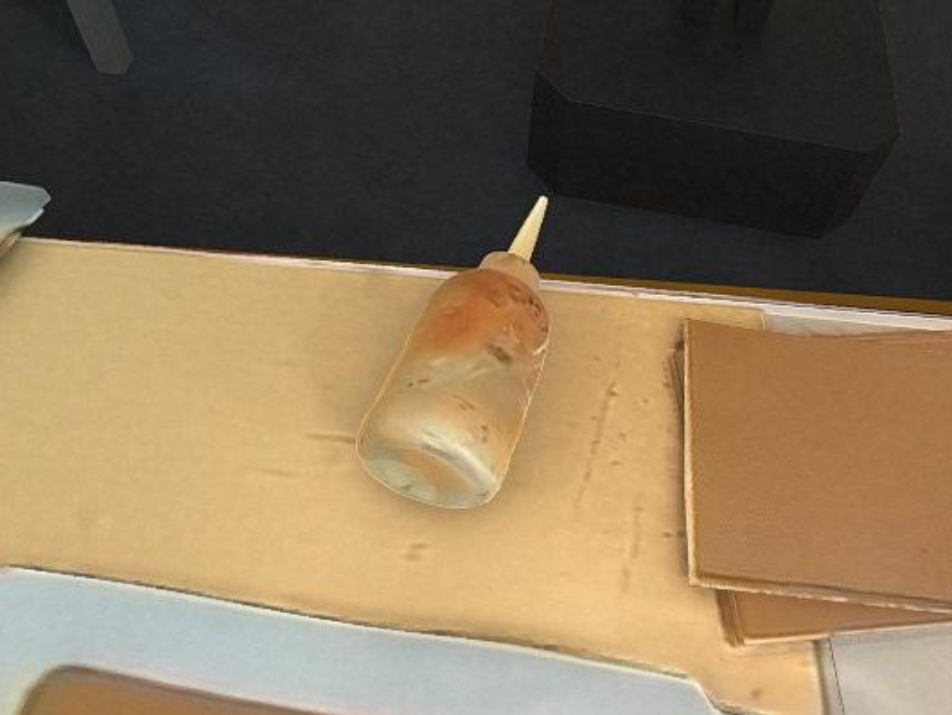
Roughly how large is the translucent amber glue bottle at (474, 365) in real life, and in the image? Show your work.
Real size ≈ 10.7 cm
Endpoints: (409, 497), (520, 275)
Apparent size = √((520 - 409)² + (497 - 275)²) = 248 px
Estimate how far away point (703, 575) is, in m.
0.335
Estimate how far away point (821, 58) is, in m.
1.384
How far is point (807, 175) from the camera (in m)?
1.317
